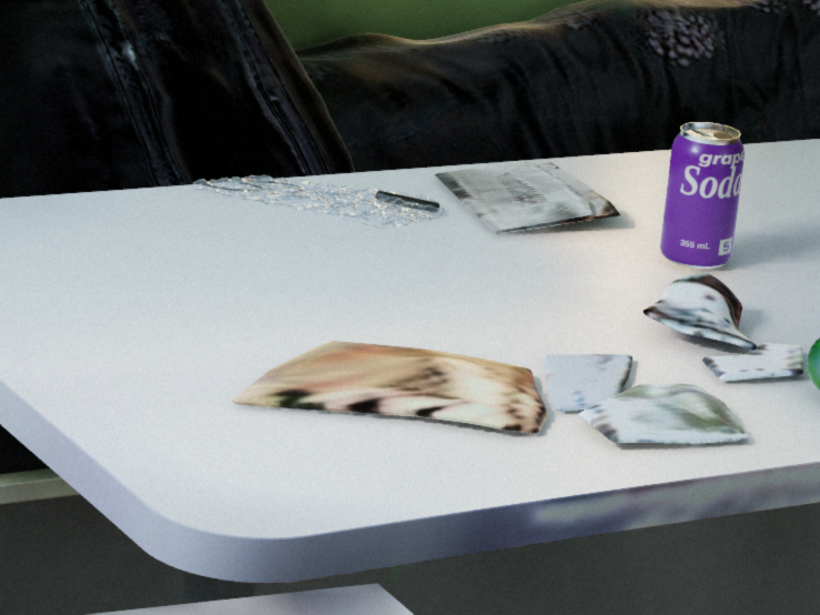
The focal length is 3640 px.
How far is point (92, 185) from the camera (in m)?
3.445
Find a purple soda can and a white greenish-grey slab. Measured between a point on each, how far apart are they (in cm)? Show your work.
Purple soda can: pixel (706, 244), depth ≈ 325.7 cm
White greenish-grey slab: pixel (688, 413), depth ≈ 287.3 cm
Offset across the image ≈ 13.1 cm
Depth offset = 325.7 − 287.3 = 38.4 cm
Distance = √(offset across the image² + depth offset²) = √(13.1² + 38.4²) = 40.6 cm
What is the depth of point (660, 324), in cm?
311.1
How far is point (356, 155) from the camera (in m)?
3.867
